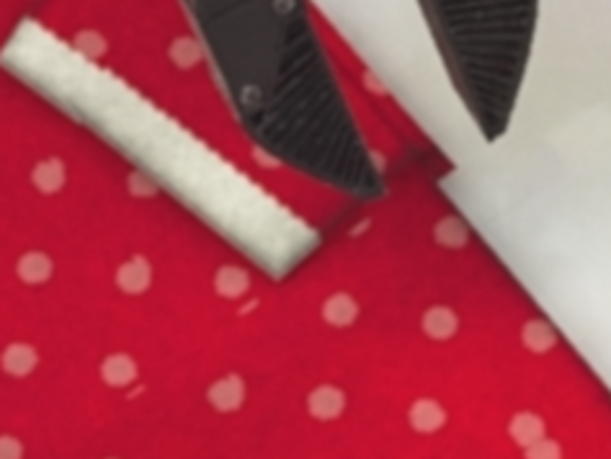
pixel <135, 45> distance from lens (cm) = 99
pixel <558, 243> range from camera (cm) = 98
estimated depth of pixel <192, 6> (cm) = 87
depth reading for pixel <413, 176> (cm) = 98
